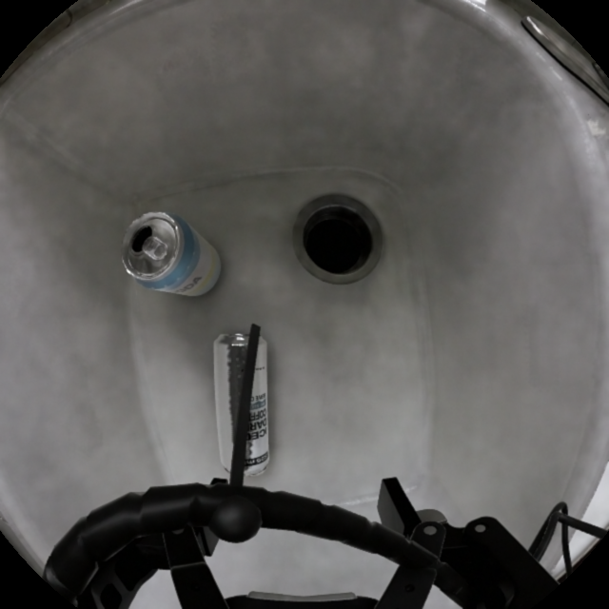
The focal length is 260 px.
Question: Tell me how far it is between the spot at pixel (442, 100) and the spot at pixel (307, 102). (Unit: millimeters) Leave out the unit.
Answer: 115

Question: the spot at pixel (442, 100) or the spot at pixel (326, 177) nearer to camera
Answer: spot at pixel (442, 100)

Question: Estimate the camera's range to the spot at pixel (37, 404). (Unit: millimeters) Leave out the unit.
Answer: 120

Question: What's the spatial distance between the spot at pixel (435, 372) and the spot at pixel (326, 177) in millimeters? Leave out the unit.
Answer: 278

Question: How far is the spot at pixel (122, 252) from me, looking through this camera in millimeters? Leave out the unit.
Answer: 170

